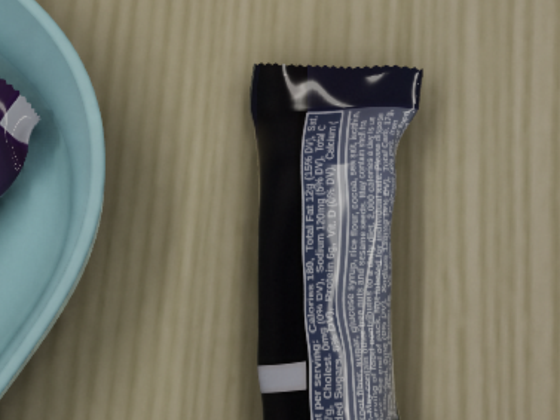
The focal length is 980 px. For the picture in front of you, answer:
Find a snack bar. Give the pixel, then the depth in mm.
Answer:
(343,377), 222 mm

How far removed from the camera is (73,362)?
0.251 metres

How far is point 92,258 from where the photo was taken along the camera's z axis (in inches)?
10.10

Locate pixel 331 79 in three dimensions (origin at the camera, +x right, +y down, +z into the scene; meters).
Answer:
(0.013, -0.033, 0.250)

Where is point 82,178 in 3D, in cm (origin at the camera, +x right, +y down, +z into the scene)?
(-4.7, -0.8, 24.1)

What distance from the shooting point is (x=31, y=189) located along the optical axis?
258 millimetres

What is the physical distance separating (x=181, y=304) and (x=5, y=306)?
0.141 ft

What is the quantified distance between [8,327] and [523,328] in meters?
0.127

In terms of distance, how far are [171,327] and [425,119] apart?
8.5 centimetres

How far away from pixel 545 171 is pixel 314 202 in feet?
0.214

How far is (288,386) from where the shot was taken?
22.6cm

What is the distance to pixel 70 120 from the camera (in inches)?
9.81

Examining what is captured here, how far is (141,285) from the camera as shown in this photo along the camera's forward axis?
0.254 m

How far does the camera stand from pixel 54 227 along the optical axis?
10.06 inches

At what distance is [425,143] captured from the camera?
25.9 centimetres
